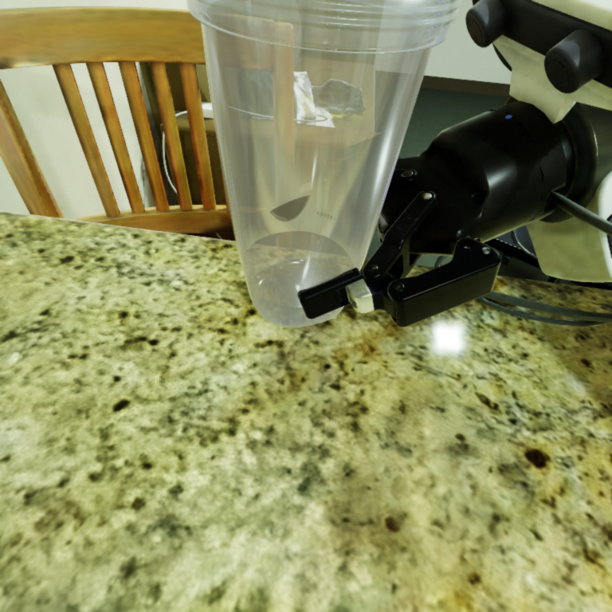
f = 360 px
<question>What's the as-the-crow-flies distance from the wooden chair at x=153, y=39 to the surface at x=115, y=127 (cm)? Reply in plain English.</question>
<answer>Best guess: 15.2 centimeters.</answer>
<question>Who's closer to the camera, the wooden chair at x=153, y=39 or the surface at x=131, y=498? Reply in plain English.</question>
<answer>Going with the surface at x=131, y=498.</answer>
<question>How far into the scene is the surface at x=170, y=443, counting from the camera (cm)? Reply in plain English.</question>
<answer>Around 19.6 centimeters.</answer>
